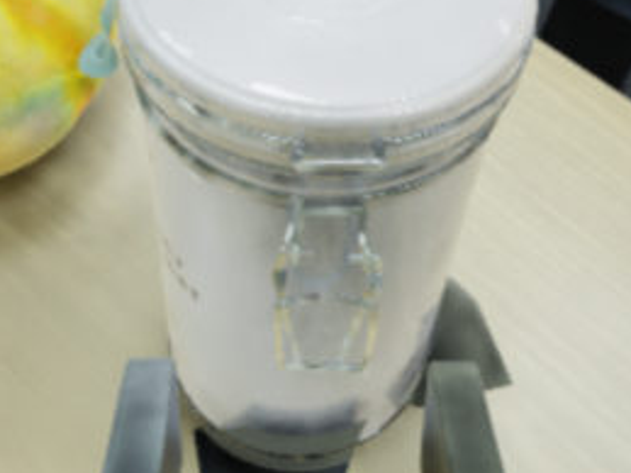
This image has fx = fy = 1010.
Input: Depth estimate for the point at <325, 88>, please. I need it in metres. No need to be exact. Format: JSON
Output: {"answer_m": 0.20}
Input: Depth estimate for the point at <578, 47>, please. I need it in metres. No need to be exact. Format: JSON
Output: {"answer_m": 0.76}
Input: Depth estimate for the white canister at <317, 240>, please. I need it in metres. No need to be exact. Format: JSON
Output: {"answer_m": 0.23}
Input: Depth estimate for the point at <434, 418>, please. I need it in metres. No need to be exact. Format: JSON
Output: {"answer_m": 0.15}
Input: Depth estimate for the point at <8, 140>, please. I need it in metres. No need to be exact. Format: JSON
Output: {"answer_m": 0.35}
Input: Depth estimate for the point at <629, 128>, please. I need it in metres. No need to be exact. Format: JSON
Output: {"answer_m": 0.41}
Input: How much more remote from the camera is the point at <66, 157> than the point at <400, 213>, in metres? No need to be exact. Format: JSON
Output: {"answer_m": 0.17}
Input: Tell me the distance between the white canister at <317, 240> and the point at <400, 213>. I need it in metres. No need to be exact. Format: JSON
Output: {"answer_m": 0.02}
